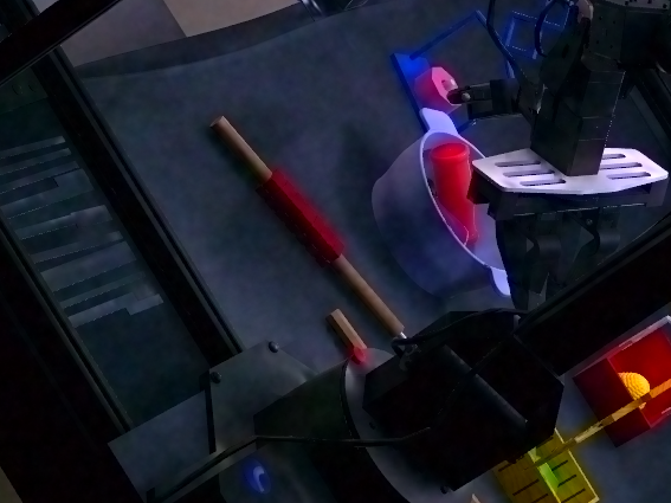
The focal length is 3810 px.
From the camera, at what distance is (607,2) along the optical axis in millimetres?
2506

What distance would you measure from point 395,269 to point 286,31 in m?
0.201

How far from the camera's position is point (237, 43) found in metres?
2.745

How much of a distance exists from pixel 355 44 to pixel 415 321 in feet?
0.848

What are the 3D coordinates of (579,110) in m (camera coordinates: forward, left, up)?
(2.602, -0.167, 0.096)

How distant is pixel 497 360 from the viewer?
7.719 ft

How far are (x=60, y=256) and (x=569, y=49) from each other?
15.62 inches

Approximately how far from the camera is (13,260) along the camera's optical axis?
2.340m

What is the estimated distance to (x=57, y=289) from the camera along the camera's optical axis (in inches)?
94.37

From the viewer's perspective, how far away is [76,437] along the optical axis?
234.0cm

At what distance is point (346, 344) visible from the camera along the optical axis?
2630 millimetres

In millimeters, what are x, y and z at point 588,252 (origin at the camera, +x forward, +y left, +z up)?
(2656, -177, -1)

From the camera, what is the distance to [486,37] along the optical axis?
3073 millimetres

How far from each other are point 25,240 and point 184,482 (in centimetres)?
20.9
